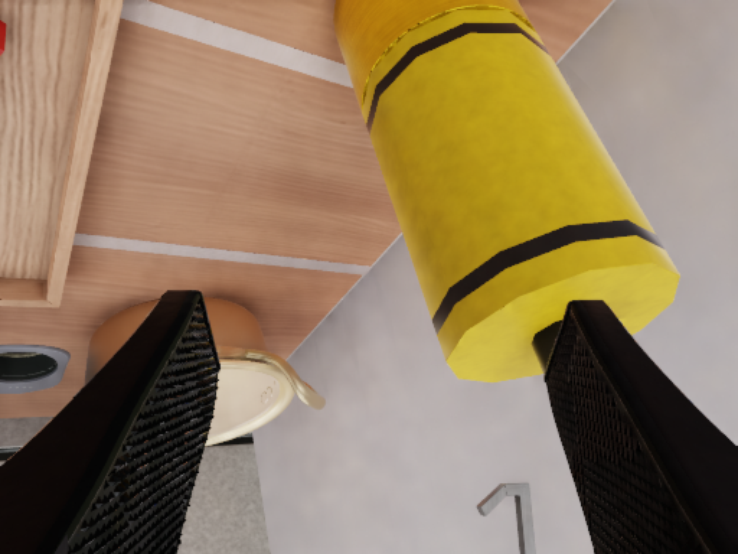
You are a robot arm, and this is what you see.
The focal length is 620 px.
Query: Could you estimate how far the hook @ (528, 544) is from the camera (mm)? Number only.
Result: 260
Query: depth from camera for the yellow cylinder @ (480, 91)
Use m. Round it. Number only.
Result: 0.21
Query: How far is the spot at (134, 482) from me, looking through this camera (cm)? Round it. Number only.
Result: 8
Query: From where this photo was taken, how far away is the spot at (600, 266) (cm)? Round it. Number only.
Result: 17
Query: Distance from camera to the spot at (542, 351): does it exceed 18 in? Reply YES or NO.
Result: NO
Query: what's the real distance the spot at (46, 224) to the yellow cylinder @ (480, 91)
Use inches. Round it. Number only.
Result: 10
